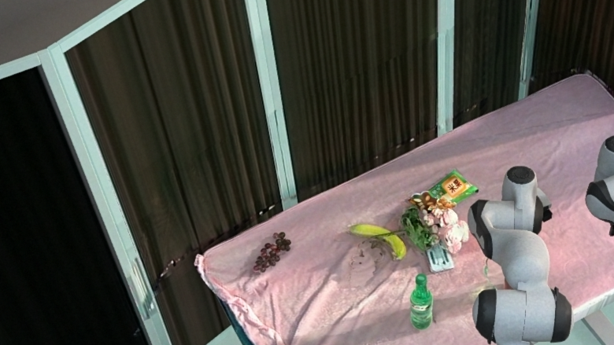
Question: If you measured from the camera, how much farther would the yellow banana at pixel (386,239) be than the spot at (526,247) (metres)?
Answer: That's about 0.9 m.

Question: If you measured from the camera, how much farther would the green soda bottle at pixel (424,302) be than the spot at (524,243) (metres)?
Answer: That's about 0.6 m.

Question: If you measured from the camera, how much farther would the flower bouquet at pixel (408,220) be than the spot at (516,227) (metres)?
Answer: That's about 0.6 m.

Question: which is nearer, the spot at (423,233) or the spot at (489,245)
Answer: Going with the spot at (489,245).

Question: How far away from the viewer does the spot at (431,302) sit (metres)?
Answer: Around 3.3 m.

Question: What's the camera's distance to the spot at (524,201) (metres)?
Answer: Somewhere near 2.9 m.

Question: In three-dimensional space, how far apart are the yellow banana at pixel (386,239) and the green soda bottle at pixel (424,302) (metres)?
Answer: Roughly 0.3 m.

